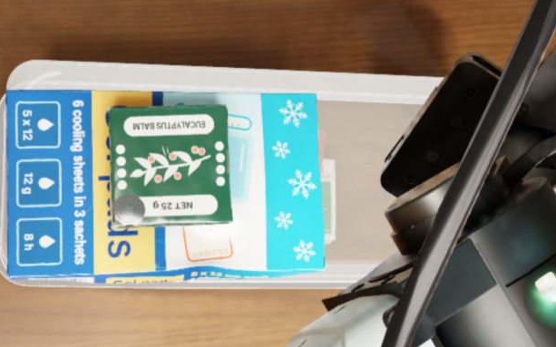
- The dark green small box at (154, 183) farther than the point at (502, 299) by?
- Roughly 285 mm
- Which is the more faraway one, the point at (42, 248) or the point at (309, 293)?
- The point at (309, 293)
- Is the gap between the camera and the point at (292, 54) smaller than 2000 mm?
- Yes
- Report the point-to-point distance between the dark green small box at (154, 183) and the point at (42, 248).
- Roughly 71 mm
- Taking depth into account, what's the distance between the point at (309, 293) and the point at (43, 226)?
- Roughly 213 mm
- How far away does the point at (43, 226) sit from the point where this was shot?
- Roughly 583 mm
